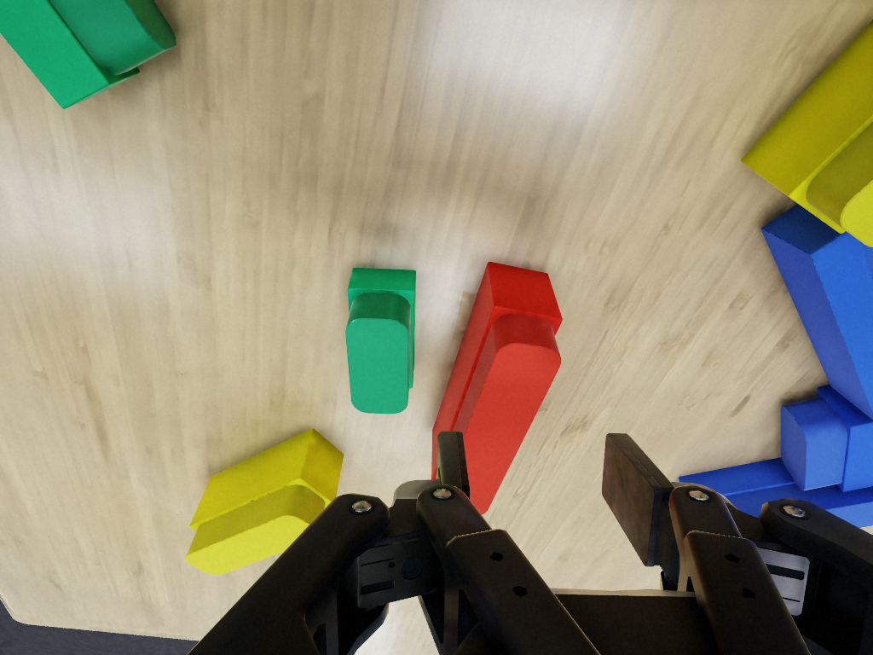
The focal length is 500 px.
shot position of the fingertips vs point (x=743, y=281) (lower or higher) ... lower
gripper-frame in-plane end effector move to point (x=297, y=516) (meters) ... left by 0.109; down by 0.082
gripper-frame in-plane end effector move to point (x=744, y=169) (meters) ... right by 0.101; up by 0.099
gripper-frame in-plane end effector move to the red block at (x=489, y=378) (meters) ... left by 0.009; up by 0.012
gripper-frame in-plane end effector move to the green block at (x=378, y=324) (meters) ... left by 0.057; up by 0.033
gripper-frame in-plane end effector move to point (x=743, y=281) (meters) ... right by 0.121; up by 0.048
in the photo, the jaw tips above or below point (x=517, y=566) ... above
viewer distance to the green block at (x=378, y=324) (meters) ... 0.220
